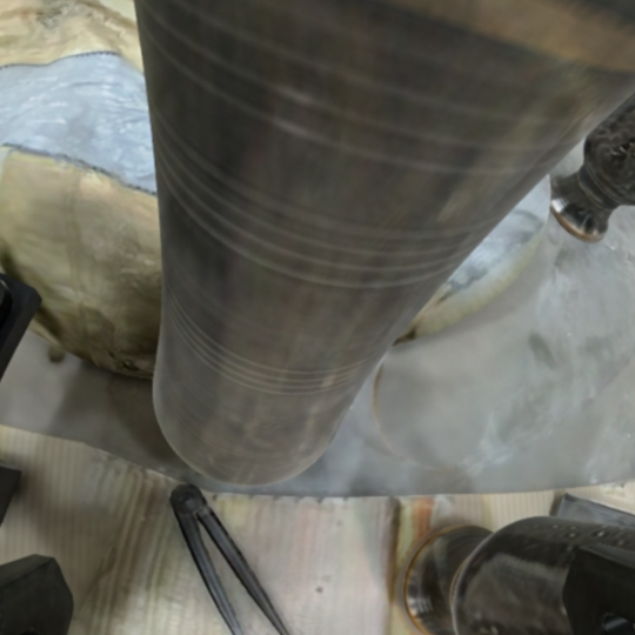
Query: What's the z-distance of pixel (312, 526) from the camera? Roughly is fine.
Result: About 0.29 m
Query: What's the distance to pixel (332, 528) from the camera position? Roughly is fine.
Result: About 0.29 m
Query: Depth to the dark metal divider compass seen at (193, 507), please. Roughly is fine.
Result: About 0.27 m
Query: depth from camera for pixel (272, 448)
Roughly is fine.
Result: About 0.15 m
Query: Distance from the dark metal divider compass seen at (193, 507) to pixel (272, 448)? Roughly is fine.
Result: About 0.16 m
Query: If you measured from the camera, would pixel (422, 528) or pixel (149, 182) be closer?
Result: Pixel (149, 182)
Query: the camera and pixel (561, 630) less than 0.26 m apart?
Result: Yes
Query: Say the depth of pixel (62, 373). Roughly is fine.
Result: About 0.30 m
